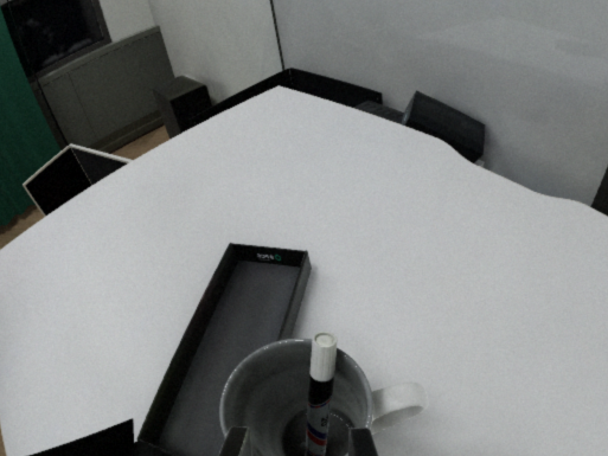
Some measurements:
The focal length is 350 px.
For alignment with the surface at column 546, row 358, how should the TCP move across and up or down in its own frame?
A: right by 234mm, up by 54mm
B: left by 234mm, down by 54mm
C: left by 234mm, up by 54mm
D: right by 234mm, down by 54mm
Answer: D
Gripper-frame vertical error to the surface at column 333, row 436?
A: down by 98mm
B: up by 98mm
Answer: A
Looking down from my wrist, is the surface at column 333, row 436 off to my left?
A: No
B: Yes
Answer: A
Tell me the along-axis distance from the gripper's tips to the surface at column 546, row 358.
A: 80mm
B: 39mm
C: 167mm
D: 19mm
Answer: C
